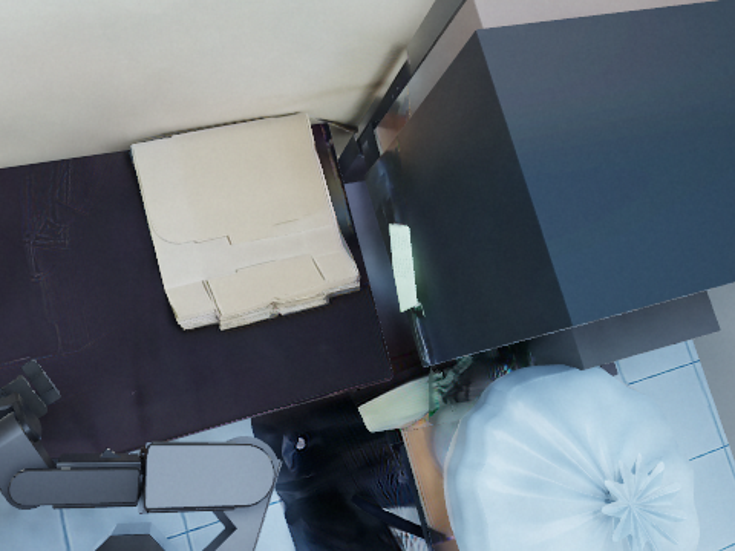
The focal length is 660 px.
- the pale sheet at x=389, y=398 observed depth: 1.548 meters
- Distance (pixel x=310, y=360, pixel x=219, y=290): 0.214 meters
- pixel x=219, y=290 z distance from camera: 1.183 meters
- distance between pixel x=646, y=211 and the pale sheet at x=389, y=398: 0.854 meters
